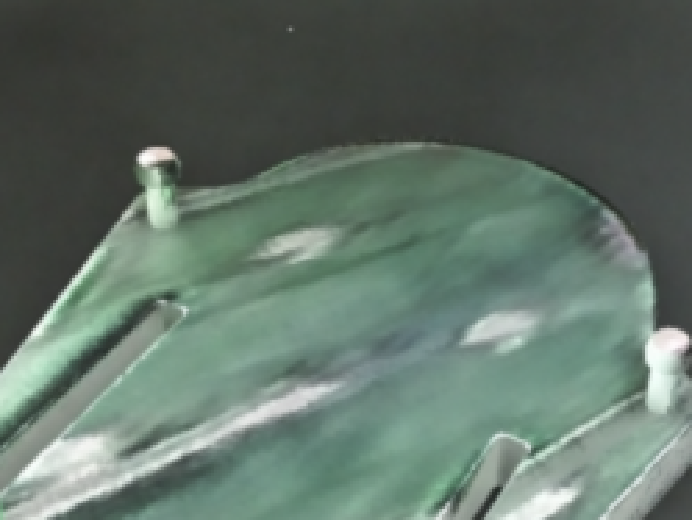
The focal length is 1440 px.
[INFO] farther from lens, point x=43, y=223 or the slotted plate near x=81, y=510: point x=43, y=223
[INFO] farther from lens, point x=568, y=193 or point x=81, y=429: point x=568, y=193
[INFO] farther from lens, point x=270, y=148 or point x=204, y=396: point x=270, y=148
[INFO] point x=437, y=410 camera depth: 39 cm
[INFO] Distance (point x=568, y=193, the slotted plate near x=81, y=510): 18 cm
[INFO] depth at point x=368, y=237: 44 cm
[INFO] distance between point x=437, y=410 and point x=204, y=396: 6 cm
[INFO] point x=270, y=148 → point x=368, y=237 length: 8 cm
